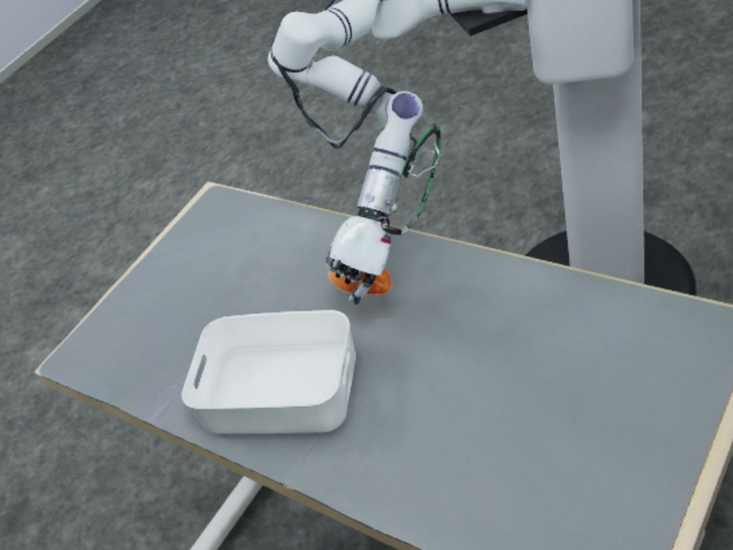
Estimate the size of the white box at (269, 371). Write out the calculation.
Physical size ≈ 28.5 cm
Edge pixels: (189, 371), (352, 371)
Size in pixels = 352 - 189 = 163 px
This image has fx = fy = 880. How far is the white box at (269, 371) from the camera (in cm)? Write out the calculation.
Distance = focal length × physical size / size in pixels = 880 × 28.5 / 163 = 153.9 cm
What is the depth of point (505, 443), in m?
1.34
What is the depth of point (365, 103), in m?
1.47
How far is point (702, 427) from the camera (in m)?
1.27
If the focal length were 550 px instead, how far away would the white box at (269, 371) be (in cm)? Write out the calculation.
Distance = focal length × physical size / size in pixels = 550 × 28.5 / 163 = 96.2 cm
